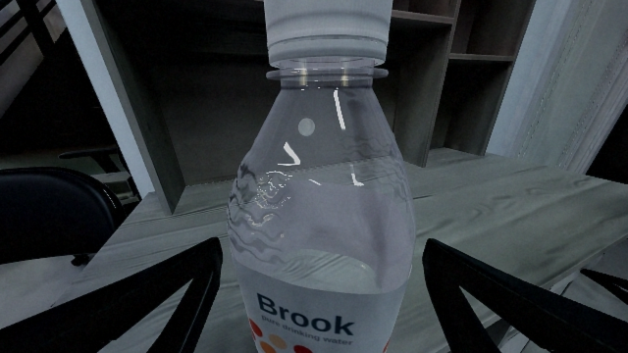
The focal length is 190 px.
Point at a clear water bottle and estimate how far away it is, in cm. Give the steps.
Position in the image: (300, 268)
Endpoints: (227, 204), (413, 204)
Apparent span = 413 − 227 = 186 px
Actual span ≈ 5.0 cm
Distance from the camera = focal length × actual span ÷ apparent span = 190 × 5.0 ÷ 186 = 5.1 cm
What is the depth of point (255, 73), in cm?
43.8
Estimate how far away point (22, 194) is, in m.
0.39
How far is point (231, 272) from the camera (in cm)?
24.1
